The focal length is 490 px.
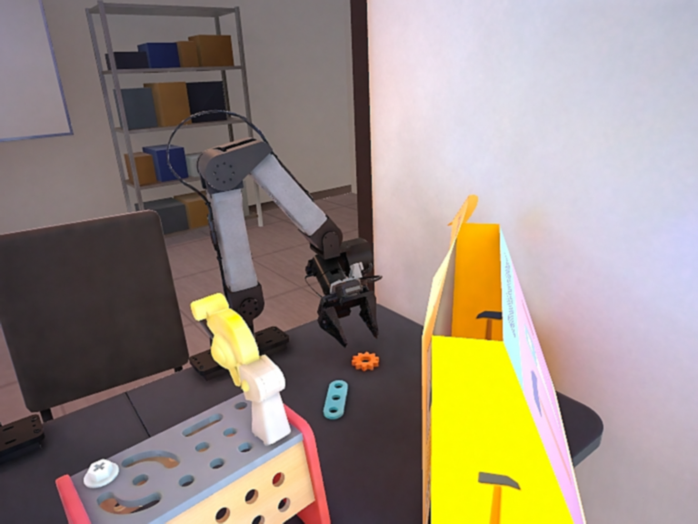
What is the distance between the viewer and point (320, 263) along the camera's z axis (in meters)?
1.02

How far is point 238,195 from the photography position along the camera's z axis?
34.69 inches

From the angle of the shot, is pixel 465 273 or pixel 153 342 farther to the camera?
pixel 153 342

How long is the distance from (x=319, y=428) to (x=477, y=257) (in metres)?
0.39

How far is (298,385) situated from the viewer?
36.25 inches

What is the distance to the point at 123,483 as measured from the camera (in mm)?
511

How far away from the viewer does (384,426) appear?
805 millimetres

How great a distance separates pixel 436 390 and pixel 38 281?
43.43 inches

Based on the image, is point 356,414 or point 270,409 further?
point 356,414

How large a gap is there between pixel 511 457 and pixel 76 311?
1.14m

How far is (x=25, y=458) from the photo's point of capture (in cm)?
77.0

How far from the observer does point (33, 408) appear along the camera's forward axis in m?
1.24

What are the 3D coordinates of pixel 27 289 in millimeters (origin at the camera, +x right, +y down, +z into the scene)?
(-779, 67, 1187)

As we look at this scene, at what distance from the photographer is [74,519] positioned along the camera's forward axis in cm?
46.2

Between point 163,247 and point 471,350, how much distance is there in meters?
1.08

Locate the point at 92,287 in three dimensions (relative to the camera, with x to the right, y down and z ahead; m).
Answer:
(-0.660, 0.067, 1.259)
